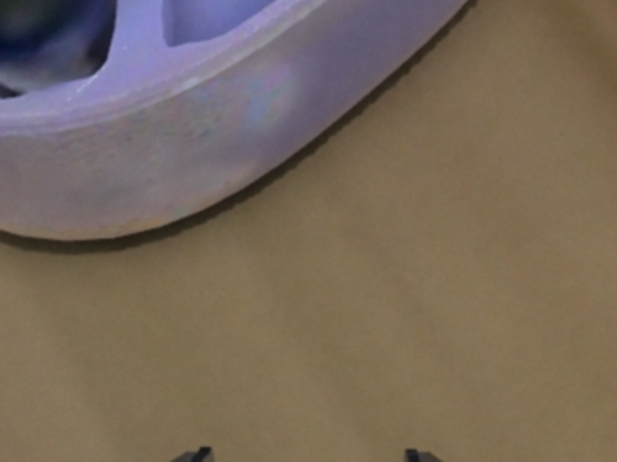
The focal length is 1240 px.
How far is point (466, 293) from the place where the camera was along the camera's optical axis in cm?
17.2

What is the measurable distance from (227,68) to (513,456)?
0.212ft

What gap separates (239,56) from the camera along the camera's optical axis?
13.9 cm

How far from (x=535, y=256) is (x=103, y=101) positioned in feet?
0.222

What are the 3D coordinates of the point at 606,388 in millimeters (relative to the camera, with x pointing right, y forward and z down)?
(40, 166, 21)

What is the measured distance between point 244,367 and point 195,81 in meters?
0.047

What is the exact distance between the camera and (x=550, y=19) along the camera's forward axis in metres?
0.187

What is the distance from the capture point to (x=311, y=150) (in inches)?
7.10

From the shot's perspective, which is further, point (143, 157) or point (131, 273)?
point (131, 273)

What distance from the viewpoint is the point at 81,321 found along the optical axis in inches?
6.76

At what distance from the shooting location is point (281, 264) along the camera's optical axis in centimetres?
17.4

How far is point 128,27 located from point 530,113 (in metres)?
0.067

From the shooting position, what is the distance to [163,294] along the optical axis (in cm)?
17.3

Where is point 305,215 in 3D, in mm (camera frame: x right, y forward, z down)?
(0, 177, -2)

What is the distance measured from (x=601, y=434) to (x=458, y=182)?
0.041m

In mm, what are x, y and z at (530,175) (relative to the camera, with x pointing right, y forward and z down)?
(32, 178, -8)

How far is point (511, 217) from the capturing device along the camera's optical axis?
17.6cm

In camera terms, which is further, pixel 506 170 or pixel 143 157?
pixel 506 170

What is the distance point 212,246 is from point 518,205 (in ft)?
0.144

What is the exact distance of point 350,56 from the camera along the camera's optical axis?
0.159m
